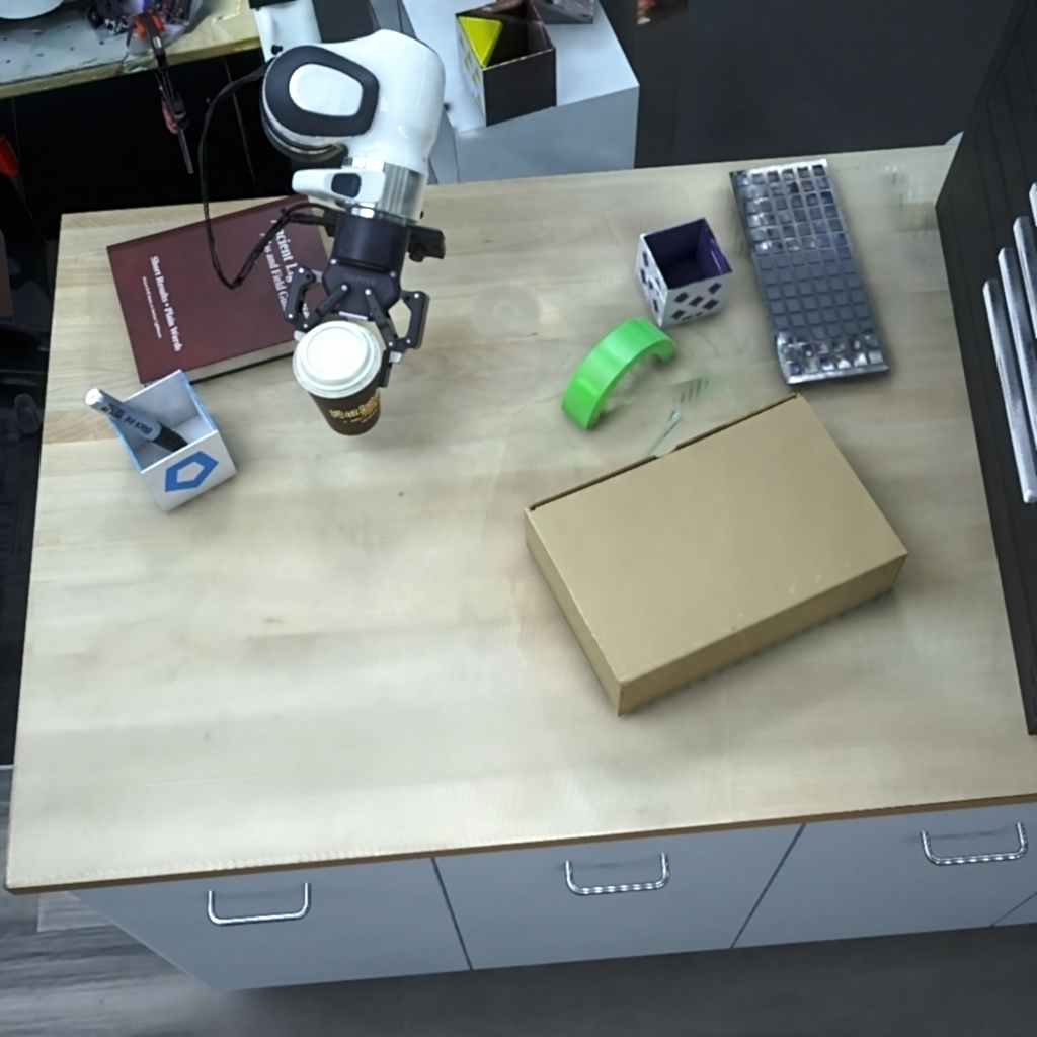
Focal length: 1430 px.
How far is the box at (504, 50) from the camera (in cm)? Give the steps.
Actual span ~ 16.4 cm
Edge pixels: (490, 3), (524, 115)
Span in the image = sqrt((524 - 490)**2 + (115 - 3)**2) = 117 px
Distance from the camera = focal length * actual span / span in the image = 1430 * 16.4 / 117 = 200.4 cm
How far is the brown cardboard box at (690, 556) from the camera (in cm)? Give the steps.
Actual span ~ 32.9 cm
Edge pixels: (564, 616), (857, 478)
Span in the image = sqrt((857 - 564)**2 + (616 - 478)**2) = 324 px
Distance from the camera = focal length * actual span / span in the image = 1430 * 32.9 / 324 = 145.2 cm
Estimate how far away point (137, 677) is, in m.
1.47
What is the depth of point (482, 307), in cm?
166.3
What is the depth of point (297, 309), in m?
1.48
